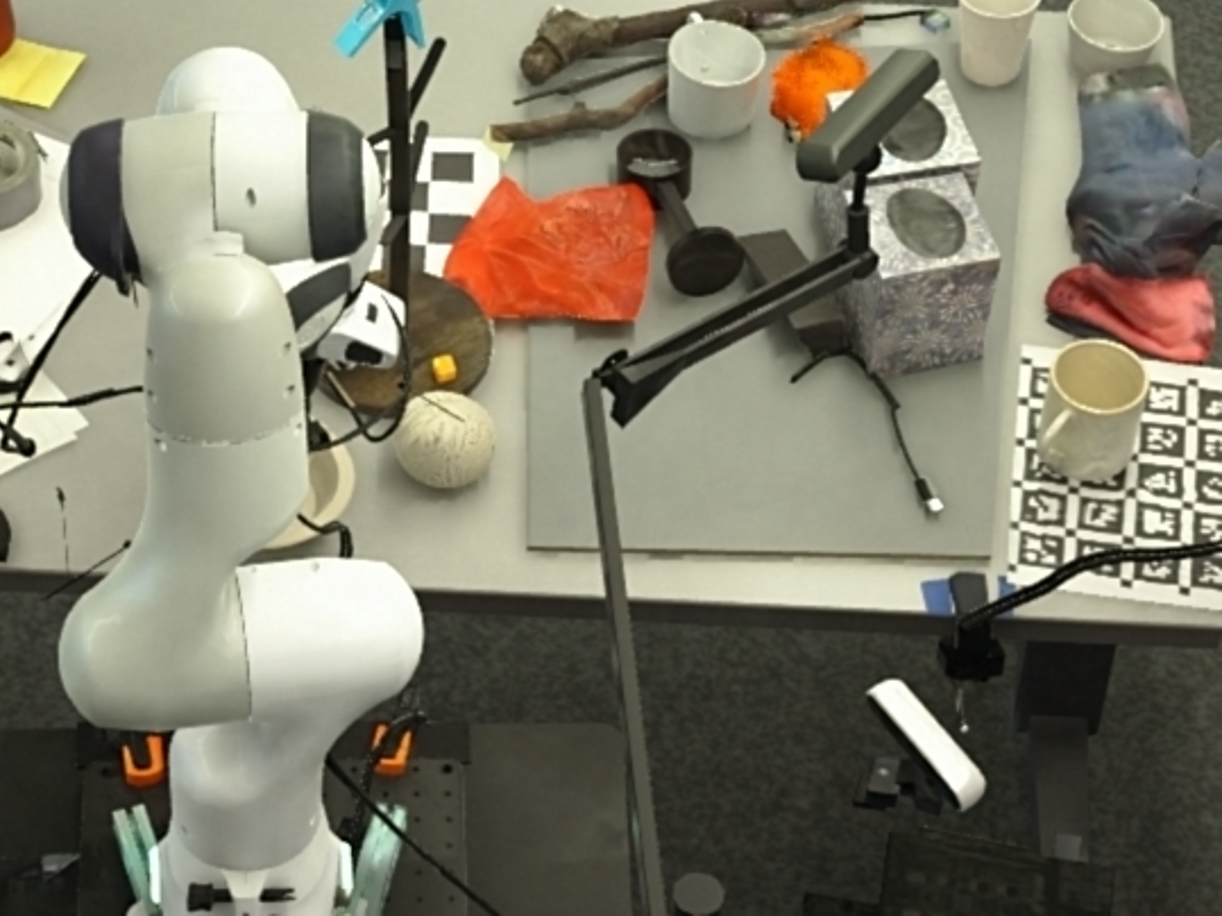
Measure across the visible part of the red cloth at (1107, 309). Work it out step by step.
Real span ≈ 15.2 cm
Edge pixels: (1045, 304), (1215, 318)
Span in the image = √((1215 − 1045)² + (318 − 304)²) = 171 px
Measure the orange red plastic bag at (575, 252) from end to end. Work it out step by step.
Real span ≈ 18.2 cm
Edge pixels: (453, 244), (648, 257)
Span in the image = √((648 − 453)² + (257 − 244)²) = 195 px
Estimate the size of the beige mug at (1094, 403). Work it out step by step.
Real span ≈ 12.3 cm
Edge pixels: (1079, 480), (1107, 340)
Span in the image = √((1107 − 1079)² + (480 − 340)²) = 143 px
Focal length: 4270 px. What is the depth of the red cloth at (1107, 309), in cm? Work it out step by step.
Distance from the camera = focal length × real span / span in the image = 4270 × 15.2 / 171 = 379.6 cm
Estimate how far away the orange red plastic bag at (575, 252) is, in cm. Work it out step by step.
Distance from the camera = focal length × real span / span in the image = 4270 × 18.2 / 195 = 398.5 cm
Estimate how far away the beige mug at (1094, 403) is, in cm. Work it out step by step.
Distance from the camera = focal length × real span / span in the image = 4270 × 12.3 / 143 = 367.3 cm
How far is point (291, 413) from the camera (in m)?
2.917
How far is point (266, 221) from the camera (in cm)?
291.5
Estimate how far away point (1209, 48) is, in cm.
518.9
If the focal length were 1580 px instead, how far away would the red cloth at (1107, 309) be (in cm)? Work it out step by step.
Distance from the camera = focal length × real span / span in the image = 1580 × 15.2 / 171 = 140.4 cm
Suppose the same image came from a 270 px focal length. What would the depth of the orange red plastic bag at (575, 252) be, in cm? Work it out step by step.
Distance from the camera = focal length × real span / span in the image = 270 × 18.2 / 195 = 25.2 cm
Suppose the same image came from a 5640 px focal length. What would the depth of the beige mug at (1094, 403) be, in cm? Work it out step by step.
Distance from the camera = focal length × real span / span in the image = 5640 × 12.3 / 143 = 485.1 cm
